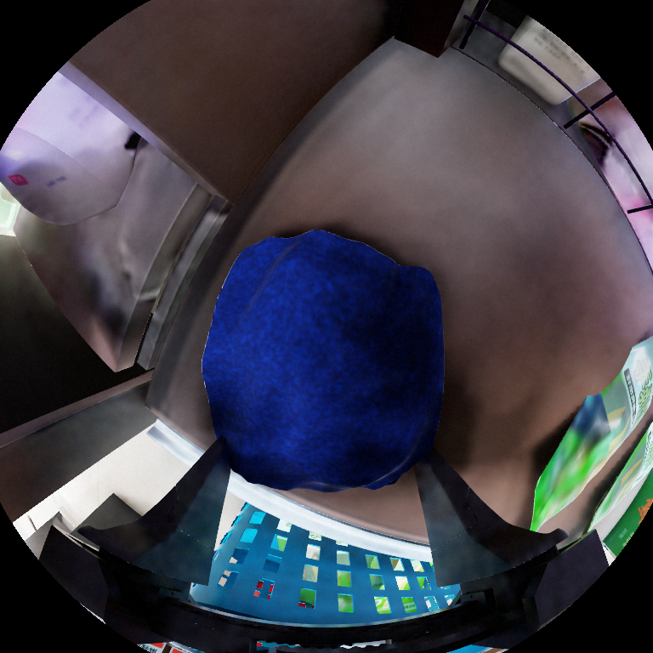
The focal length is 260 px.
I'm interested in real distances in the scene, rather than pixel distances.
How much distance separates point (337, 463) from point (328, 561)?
139mm

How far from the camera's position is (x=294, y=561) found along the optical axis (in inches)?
5.12

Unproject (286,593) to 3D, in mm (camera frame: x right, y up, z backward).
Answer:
(-25, -171, -98)

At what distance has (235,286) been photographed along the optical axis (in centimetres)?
8.7

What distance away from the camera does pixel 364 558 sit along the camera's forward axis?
15.1cm

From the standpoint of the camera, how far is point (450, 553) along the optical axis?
0.061m

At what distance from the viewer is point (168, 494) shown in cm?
6.8

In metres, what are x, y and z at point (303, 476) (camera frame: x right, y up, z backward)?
(-0.010, -0.065, -0.098)

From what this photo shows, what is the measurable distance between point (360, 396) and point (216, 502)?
0.254 ft

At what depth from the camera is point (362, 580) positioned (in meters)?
0.125

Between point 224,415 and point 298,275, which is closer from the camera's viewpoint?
point 298,275

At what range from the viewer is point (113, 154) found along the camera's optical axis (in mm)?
86

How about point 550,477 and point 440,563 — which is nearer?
point 440,563

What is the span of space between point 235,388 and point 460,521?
9.9cm

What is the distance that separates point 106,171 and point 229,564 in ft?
0.854

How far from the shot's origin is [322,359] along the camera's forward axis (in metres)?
0.086
